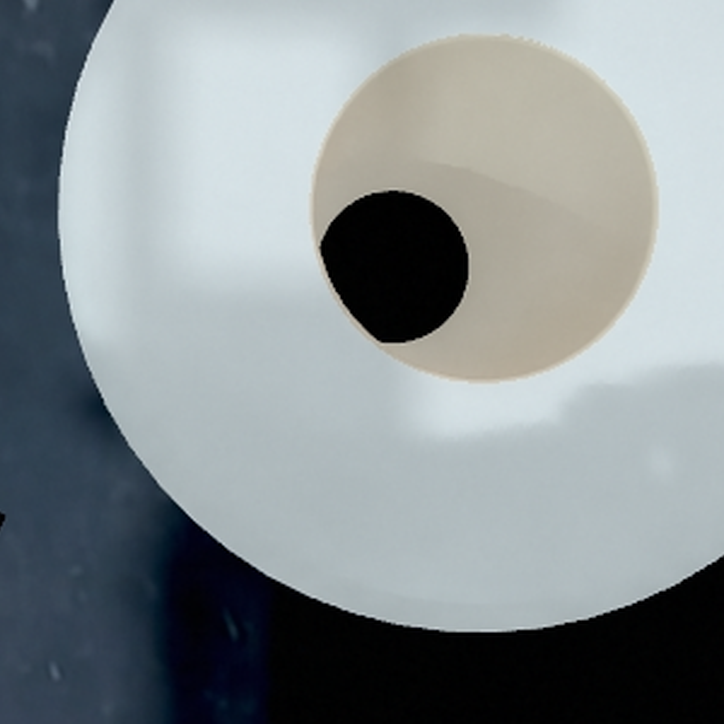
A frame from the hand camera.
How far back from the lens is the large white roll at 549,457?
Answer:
Approximately 114 mm.
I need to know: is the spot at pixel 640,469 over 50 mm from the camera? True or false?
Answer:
True.
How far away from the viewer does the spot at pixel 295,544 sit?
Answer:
Approximately 115 mm.
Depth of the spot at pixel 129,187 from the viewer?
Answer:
Approximately 115 mm.
